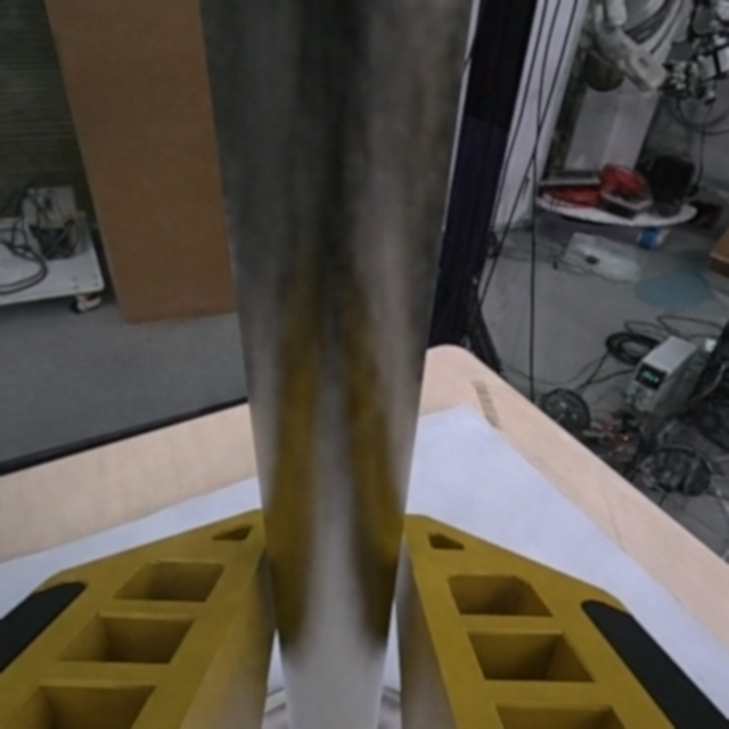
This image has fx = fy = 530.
[request] How far is the spot at pixel <119, 342> from me, looking through this camera?
Options: 34 centimetres | 16 centimetres | 161 centimetres | 74 centimetres
[reply] 161 centimetres
[request] For this photo, is the spot at pixel <408, 74> or the spot at pixel <519, 29> closer to the camera?
Options: the spot at pixel <519, 29> | the spot at pixel <408, 74>
[reply] the spot at pixel <408, 74>
[request] More than 10 centimetres between the camera and the spot at pixel <485, 673>?
Options: No | Yes
[reply] No
[request] Farther one, the spot at pixel <139, 289> or the spot at pixel <209, 617>?
Options: the spot at pixel <139, 289> | the spot at pixel <209, 617>
[reply] the spot at pixel <139, 289>
[request] How far into the scene is the spot at pixel <493, 78>, counting from the camera?
Options: 162 centimetres | 370 centimetres | 245 centimetres | 107 centimetres
[reply] 107 centimetres
[request] Give an estimate of the distance between the spot at pixel <408, 74> and the spot at pixel <139, 289>.
Options: 37 centimetres | 377 centimetres | 174 centimetres | 81 centimetres
[reply] 174 centimetres
